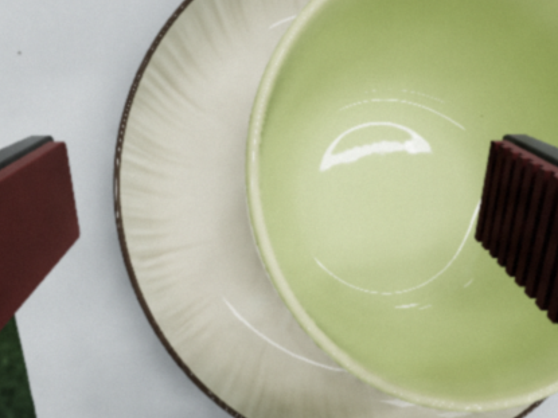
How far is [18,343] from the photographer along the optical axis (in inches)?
28.43

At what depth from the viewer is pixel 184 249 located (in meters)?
0.18

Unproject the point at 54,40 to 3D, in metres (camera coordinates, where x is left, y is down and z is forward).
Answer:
(0.080, -0.059, 0.191)

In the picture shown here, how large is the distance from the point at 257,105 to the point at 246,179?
0.70 inches

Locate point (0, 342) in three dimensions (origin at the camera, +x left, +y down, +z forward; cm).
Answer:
(39.0, 18.6, 71.7)

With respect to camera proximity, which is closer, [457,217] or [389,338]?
[389,338]

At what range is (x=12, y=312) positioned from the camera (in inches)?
3.27

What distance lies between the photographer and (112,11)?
0.20 m

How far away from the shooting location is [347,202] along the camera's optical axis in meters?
0.19

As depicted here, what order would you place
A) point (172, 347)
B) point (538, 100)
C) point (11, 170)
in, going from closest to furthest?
point (11, 170)
point (172, 347)
point (538, 100)

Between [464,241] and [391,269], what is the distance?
0.03 metres

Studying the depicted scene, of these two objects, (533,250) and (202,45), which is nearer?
(533,250)

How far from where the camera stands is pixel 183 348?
162mm

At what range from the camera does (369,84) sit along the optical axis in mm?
192

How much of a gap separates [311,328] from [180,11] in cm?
10.8

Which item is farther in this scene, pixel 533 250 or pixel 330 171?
pixel 330 171

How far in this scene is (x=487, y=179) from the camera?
111 mm

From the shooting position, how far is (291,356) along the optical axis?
18.7 cm

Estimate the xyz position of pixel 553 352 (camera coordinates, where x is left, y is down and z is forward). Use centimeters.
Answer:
(-7.8, 4.1, 15.1)

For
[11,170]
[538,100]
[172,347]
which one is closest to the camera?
[11,170]

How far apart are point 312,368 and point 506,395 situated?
7.0cm

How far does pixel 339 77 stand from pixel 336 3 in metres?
0.04

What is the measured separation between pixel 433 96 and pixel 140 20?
0.360ft
